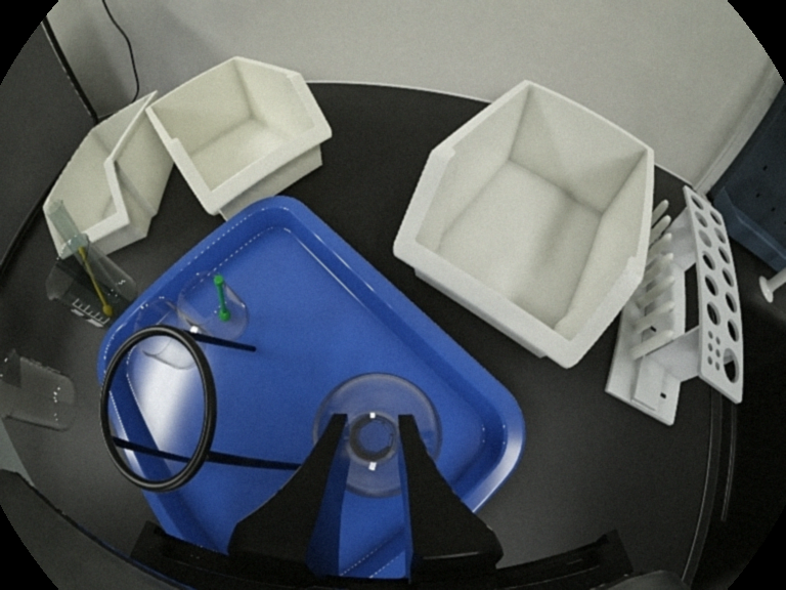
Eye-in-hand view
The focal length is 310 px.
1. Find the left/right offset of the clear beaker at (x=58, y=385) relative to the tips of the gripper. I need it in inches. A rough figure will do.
14 inches to the left or so.
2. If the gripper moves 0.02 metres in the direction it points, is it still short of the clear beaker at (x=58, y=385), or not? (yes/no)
Yes.
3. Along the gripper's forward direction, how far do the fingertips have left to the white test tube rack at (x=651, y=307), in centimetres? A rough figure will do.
Looks like 13 centimetres.
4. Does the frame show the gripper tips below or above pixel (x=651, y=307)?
In the frame, the gripper tips are below pixel (x=651, y=307).
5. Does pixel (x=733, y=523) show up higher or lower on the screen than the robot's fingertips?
Pixel (x=733, y=523) is lower in the picture.
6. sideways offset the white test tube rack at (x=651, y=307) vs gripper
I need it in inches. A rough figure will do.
I'd say 11 inches to the right.
